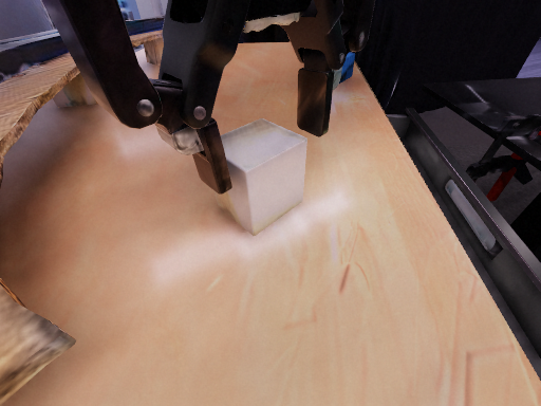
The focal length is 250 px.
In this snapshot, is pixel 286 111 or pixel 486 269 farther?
pixel 486 269

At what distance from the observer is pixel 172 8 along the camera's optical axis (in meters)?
0.091

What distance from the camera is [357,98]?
304 mm

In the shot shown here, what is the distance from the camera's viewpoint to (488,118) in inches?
21.93

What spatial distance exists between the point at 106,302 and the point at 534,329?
1.406 ft

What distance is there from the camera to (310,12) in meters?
0.113

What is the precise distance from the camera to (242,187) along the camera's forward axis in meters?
0.127

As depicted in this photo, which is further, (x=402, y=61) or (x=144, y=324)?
(x=402, y=61)

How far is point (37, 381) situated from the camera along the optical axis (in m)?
0.100

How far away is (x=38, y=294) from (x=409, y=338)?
0.183 metres

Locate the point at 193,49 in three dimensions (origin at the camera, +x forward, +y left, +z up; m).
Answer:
(0.082, 0.026, 0.051)

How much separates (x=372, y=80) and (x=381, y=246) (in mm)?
1568

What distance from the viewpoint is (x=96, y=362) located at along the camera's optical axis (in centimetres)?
10.4

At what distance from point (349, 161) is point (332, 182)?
0.034 metres

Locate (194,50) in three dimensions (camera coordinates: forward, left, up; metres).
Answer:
(0.082, 0.025, 0.051)

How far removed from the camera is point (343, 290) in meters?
0.124

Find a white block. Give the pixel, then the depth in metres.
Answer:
[273,161], 0.127 metres

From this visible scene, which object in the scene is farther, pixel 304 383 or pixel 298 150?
pixel 298 150
